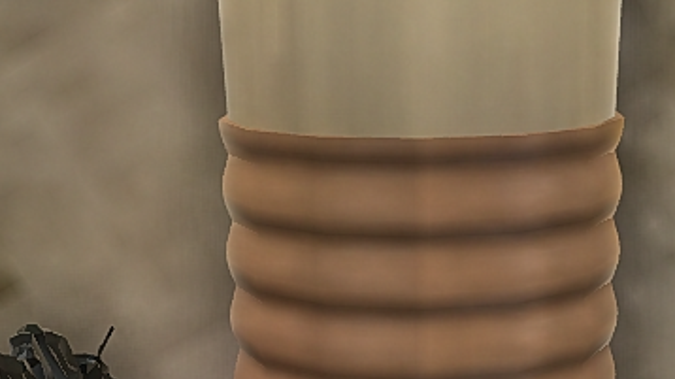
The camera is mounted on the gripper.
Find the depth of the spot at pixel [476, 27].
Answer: 65 mm
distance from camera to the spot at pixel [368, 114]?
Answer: 66 mm
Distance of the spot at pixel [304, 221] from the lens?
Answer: 69 mm
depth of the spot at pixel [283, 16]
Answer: 68 mm
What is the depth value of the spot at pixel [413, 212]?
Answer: 66 mm
